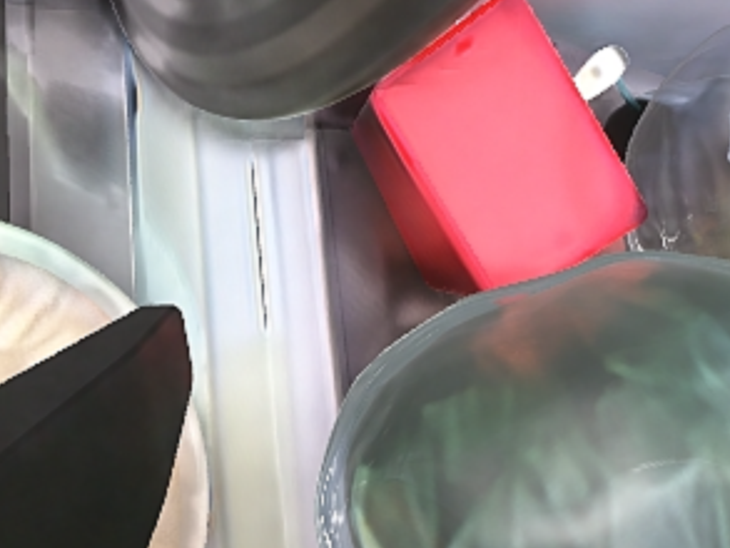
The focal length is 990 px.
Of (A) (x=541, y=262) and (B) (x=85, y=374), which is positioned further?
(A) (x=541, y=262)

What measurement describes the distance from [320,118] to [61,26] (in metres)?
0.21

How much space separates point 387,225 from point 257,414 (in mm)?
113

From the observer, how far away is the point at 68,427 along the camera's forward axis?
8.9cm

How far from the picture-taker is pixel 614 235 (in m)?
0.41

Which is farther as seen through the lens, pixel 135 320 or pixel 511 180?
pixel 511 180

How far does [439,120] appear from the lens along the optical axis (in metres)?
0.38

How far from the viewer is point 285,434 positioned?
17.60 inches

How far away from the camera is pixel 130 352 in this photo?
0.10 meters

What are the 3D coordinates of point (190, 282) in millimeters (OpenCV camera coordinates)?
(-88, 3, 529)

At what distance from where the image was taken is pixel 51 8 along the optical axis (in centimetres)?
55.7

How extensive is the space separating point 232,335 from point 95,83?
0.565 feet

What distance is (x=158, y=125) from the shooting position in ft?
1.85

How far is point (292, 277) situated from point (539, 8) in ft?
0.65

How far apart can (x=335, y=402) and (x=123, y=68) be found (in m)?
0.27

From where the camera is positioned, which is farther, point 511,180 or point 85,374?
point 511,180

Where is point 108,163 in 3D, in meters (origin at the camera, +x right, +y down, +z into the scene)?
(-0.137, -0.061, 0.556)

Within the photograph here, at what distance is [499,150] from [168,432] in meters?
0.29

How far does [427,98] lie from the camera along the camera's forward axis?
37.9 cm

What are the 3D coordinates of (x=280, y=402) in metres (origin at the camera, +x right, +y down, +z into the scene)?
(-0.036, 0.056, 0.451)

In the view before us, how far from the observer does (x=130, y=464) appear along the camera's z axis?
0.10 meters
